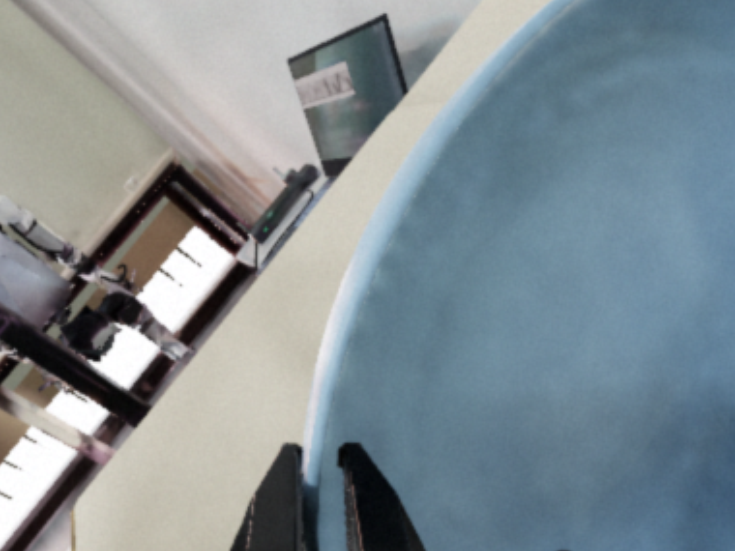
Q: I need to know if pixel <532, 225> is closer than 200 mm to the camera. Answer in JSON.
A: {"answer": true}
Q: Work out how far pixel <666, 213> is from the camera's viewpoint. I need it in mm. Answer in JSON.
A: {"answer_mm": 168}
Q: Looking at this photo, what's the depth of pixel <215, 544>? I need it in mm. Answer in JSON.
A: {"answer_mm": 410}
Q: Pixel <724, 511> is how far from the camera? I need it in mm. Answer in JSON.
A: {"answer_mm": 205}
